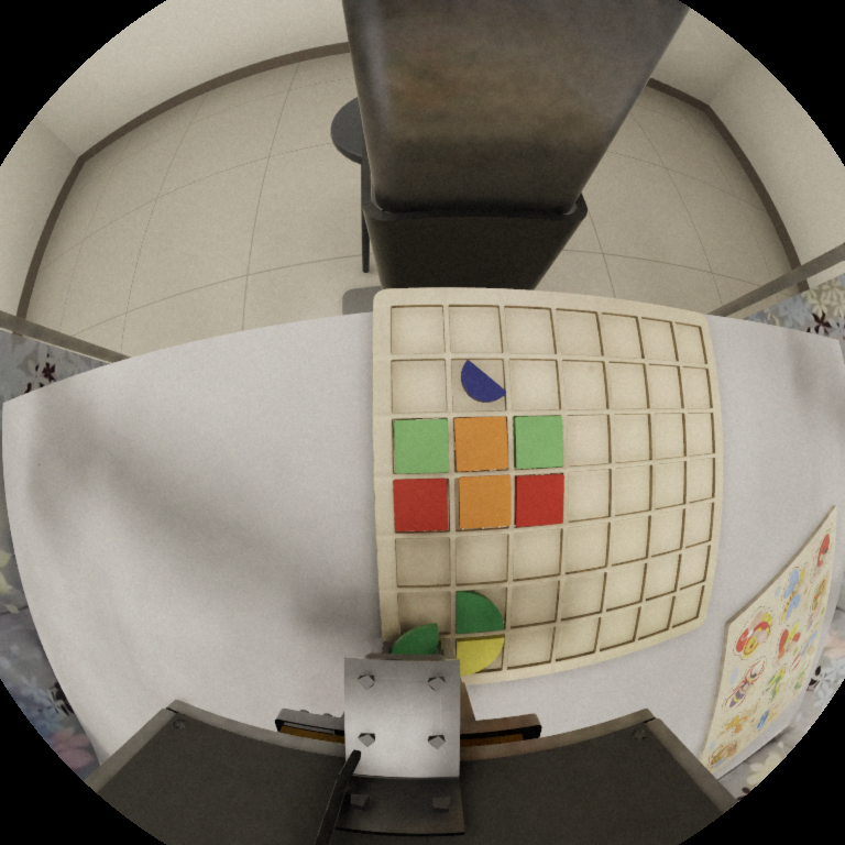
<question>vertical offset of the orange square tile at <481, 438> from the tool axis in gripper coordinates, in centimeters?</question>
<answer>Up 11.0cm</answer>
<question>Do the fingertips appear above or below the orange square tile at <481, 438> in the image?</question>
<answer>Below</answer>
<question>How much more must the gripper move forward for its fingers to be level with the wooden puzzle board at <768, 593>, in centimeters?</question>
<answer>1.2cm</answer>
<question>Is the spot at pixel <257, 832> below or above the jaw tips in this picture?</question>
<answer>Below</answer>
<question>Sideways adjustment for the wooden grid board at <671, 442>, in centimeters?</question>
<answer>Right 15.5cm</answer>
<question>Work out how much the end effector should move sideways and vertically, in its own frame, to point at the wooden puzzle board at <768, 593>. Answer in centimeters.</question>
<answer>Right 30.3cm and down 3.0cm</answer>
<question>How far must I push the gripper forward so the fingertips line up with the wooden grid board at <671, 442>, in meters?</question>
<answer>0.012m</answer>
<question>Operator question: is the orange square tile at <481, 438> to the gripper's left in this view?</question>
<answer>No</answer>
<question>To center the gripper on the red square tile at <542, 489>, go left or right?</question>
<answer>Right</answer>
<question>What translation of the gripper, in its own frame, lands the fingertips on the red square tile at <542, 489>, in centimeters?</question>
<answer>Right 6.5cm, up 8.4cm and forward 0.8cm</answer>
